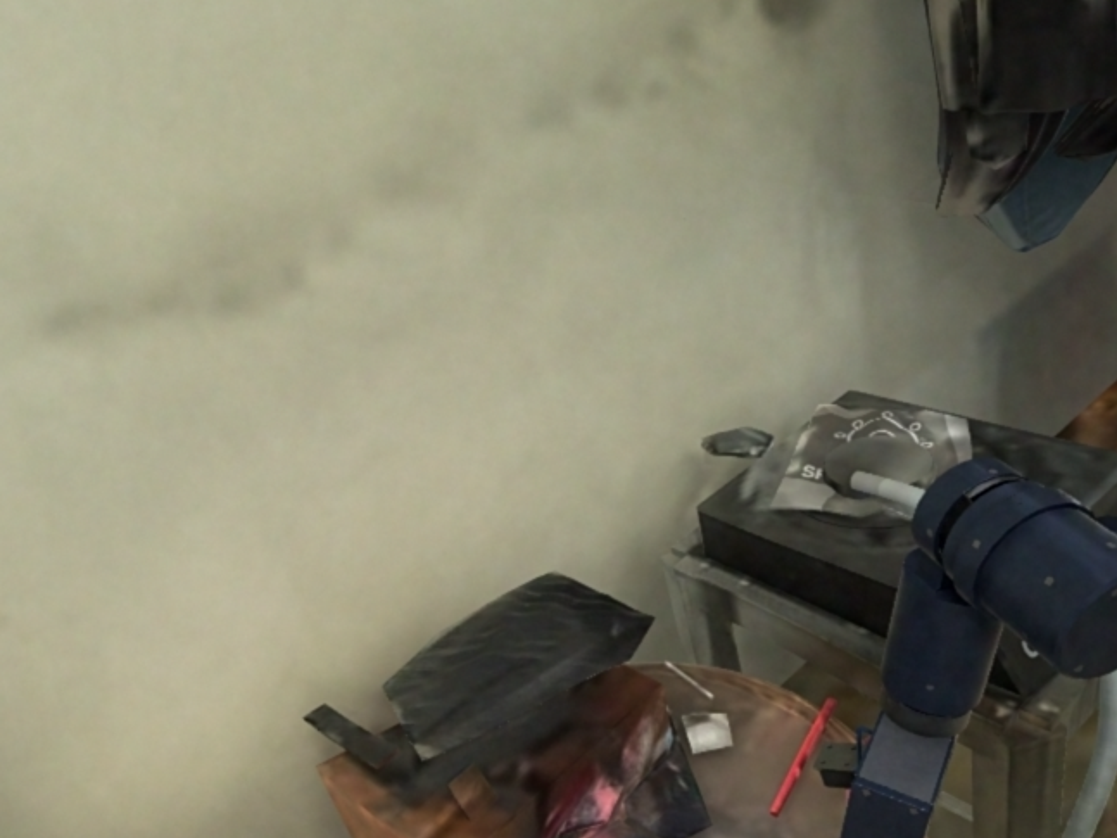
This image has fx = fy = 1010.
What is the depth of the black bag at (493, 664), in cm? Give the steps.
Physical size ≈ 23.1 cm
Endpoints: (397, 713), (618, 601)
Size in the image = √((618 − 397)² + (713 − 601)²) = 248 px
Distance from the camera = focal length × physical size / size in the image = 1010 × 23.1 / 248 = 94.1 cm
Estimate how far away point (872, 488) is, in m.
1.053
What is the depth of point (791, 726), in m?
1.004
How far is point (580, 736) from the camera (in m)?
0.905
